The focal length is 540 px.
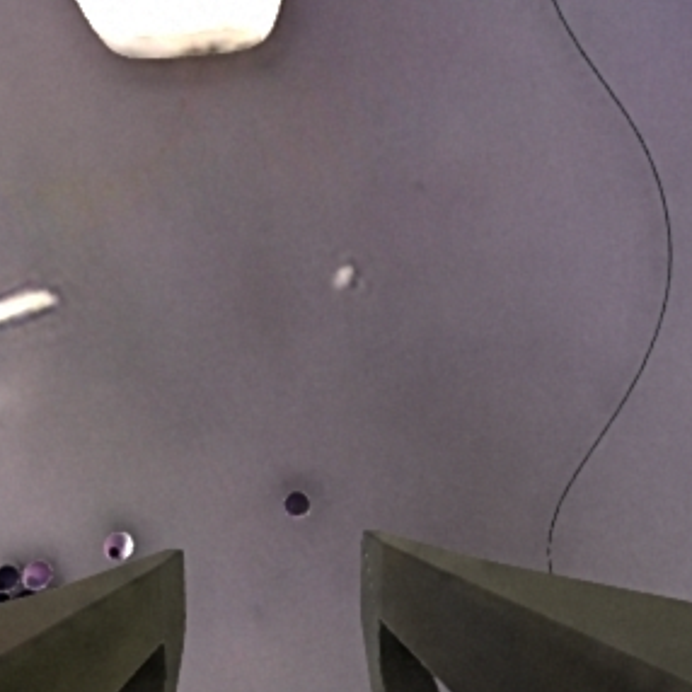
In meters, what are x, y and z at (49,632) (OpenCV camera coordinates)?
(-0.022, 0.020, 0.035)

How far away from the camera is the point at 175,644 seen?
0.237ft

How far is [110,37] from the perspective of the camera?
94 mm

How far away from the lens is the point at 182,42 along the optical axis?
0.096 m

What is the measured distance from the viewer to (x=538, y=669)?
32 mm

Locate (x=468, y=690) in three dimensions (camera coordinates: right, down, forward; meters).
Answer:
(0.008, 0.026, 0.042)

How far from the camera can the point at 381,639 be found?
2.76 inches

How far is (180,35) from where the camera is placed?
9.6 cm

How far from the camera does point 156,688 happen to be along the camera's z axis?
0.064 meters

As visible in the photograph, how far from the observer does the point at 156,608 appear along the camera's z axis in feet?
0.200

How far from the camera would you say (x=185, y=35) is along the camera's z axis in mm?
96

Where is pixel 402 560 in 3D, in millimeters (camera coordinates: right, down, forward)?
(4, 23, 58)
